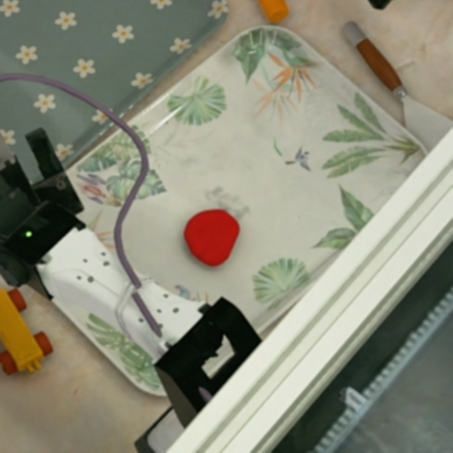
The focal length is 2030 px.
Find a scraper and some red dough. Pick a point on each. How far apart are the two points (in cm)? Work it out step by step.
Scraper: at (427, 124), depth ≈ 244.2 cm
Red dough: at (209, 247), depth ≈ 235.1 cm
Offset across the image ≈ 30.2 cm
Depth offset = 244.2 − 235.1 = 9.1 cm
Total distance = √(offset across the image² + depth offset²) = √(30.2² + 9.1²) = 31.5 cm
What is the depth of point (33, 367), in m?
2.31
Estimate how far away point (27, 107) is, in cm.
247.9
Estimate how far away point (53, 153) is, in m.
2.13
